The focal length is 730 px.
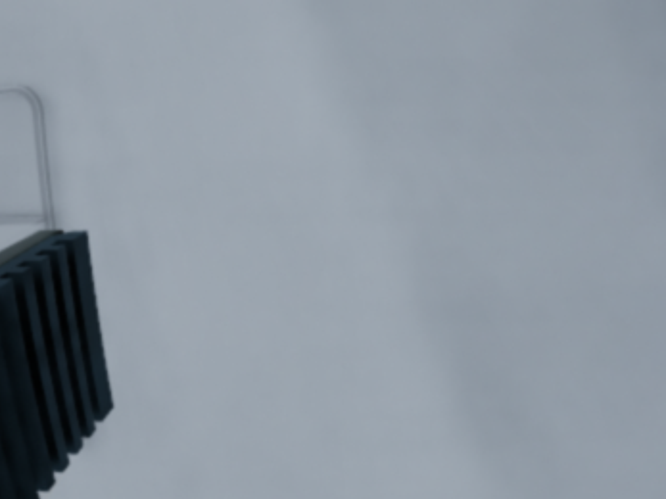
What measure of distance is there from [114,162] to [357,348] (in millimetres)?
92

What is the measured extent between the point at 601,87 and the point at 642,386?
0.309 ft

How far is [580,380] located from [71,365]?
171 millimetres

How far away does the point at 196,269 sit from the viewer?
217 mm

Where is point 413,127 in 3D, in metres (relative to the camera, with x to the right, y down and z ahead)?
(0.022, -0.034, 0.197)

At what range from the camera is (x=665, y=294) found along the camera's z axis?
0.201 metres

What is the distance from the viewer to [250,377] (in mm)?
225

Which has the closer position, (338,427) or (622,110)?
(622,110)

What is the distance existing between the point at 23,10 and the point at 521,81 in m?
0.148

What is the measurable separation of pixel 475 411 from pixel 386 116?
3.73 inches

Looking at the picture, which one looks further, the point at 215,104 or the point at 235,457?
the point at 235,457

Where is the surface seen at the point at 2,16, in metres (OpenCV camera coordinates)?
(-0.102, -0.072, 0.202)

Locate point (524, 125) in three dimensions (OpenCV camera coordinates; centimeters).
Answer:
(5.2, -3.4, 19.3)

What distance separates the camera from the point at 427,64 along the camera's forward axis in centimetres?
19.2

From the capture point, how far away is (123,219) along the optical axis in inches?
8.48

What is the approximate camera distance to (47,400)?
75mm

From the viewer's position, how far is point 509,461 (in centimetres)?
22.3

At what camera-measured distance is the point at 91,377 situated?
0.087 meters

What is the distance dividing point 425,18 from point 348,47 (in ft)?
0.073

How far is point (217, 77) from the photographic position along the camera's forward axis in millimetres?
200
